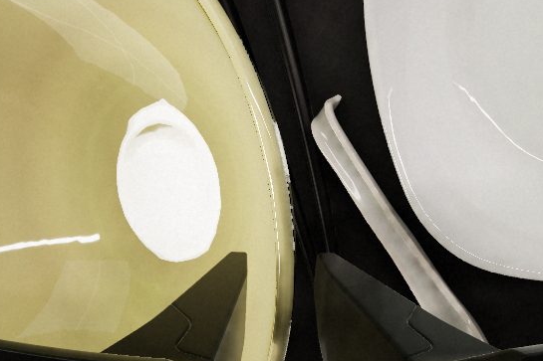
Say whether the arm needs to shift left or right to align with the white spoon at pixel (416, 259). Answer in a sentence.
With the gripper as reference, the white spoon at pixel (416, 259) sits to the right.
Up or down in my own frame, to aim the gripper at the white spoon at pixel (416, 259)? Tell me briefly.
Move down.
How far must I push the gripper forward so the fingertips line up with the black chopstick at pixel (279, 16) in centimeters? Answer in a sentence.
Moving straight along its axis, the tool tip reaches the level of the black chopstick at pixel (279, 16) after 8.7 cm.
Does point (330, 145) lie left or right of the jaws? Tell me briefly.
To center on point (330, 145), the arm must translate right.
